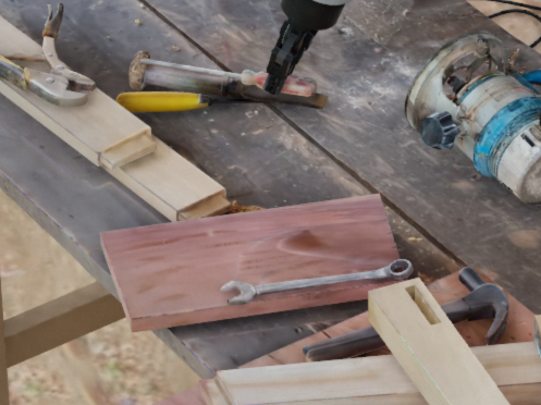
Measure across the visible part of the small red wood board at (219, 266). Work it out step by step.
True size ≈ 34.6 cm
Opposite edges: (114, 282), (395, 242)
Apparent size = √((395 - 114)² + (282 - 242)²) = 284 px
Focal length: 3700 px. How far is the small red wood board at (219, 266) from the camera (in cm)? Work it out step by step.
Distance = focal length × true size / apparent size = 3700 × 34.6 / 284 = 450.8 cm
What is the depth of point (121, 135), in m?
4.666
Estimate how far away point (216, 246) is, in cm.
450.8
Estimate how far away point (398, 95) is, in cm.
480.9
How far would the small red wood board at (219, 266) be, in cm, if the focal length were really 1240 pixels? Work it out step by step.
Distance = focal length × true size / apparent size = 1240 × 34.6 / 284 = 151.1 cm
